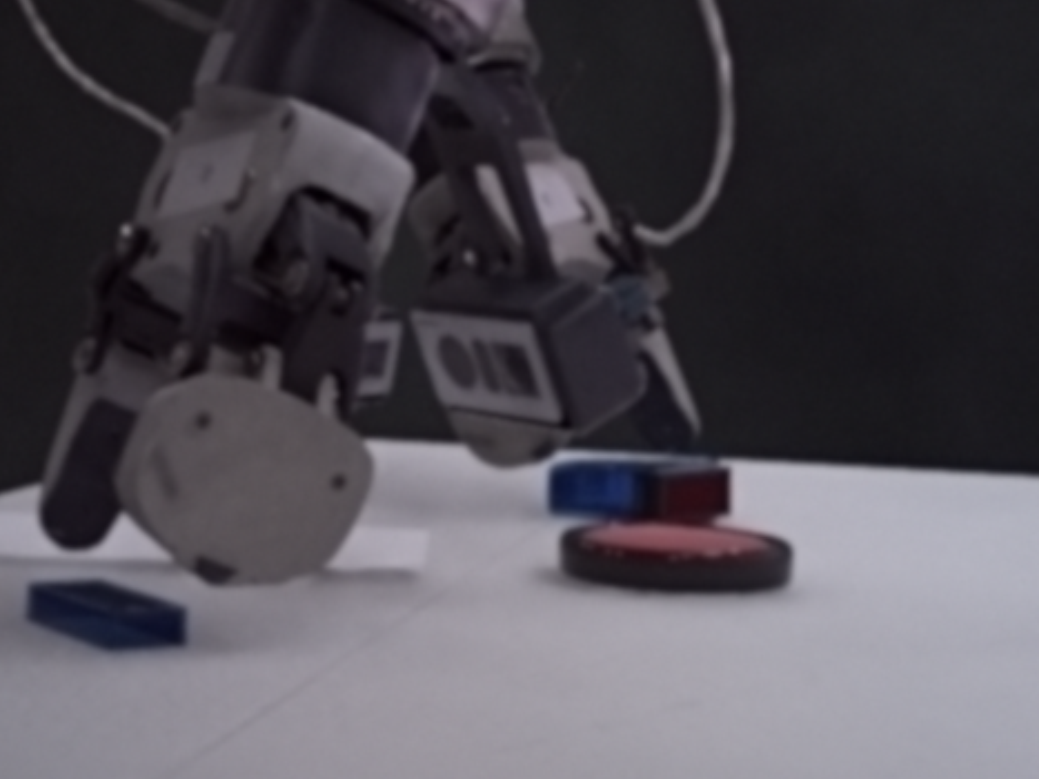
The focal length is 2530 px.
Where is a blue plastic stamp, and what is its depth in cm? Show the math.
Location: (693, 492)
Edges: (547, 490), (731, 490)
Size in the image = 731 - 547 = 184 px
Real size: about 6.6 cm
Depth = focal length * real size / size in the image = 2530 * 6.6 / 184 = 90.8 cm
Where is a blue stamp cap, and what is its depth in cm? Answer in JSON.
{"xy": [150, 628], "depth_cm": 60.6}
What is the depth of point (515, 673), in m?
0.59
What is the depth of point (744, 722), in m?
0.54
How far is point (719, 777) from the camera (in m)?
0.49
